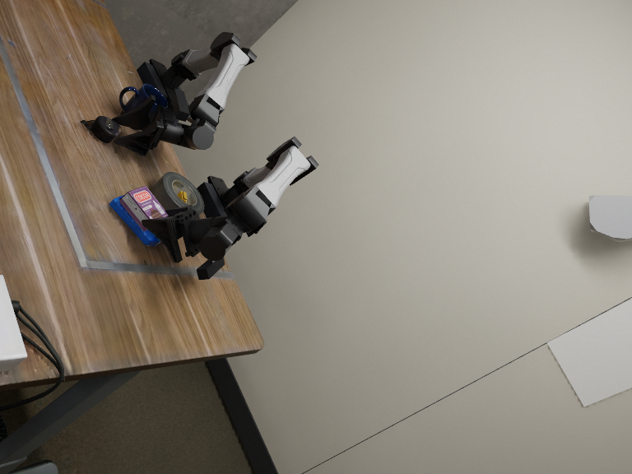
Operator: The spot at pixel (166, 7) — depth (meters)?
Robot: 2.160 meters
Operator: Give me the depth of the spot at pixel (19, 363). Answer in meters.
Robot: 0.777 meters
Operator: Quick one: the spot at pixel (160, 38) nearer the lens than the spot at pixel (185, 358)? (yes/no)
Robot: no
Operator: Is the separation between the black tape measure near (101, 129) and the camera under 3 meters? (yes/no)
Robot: yes
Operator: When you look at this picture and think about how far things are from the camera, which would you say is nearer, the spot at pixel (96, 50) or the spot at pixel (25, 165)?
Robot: the spot at pixel (25, 165)
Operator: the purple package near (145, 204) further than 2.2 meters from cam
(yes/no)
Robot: no
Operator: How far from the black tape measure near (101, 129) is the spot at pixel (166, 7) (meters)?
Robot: 1.100 meters
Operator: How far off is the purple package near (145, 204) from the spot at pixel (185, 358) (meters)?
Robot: 0.352 meters
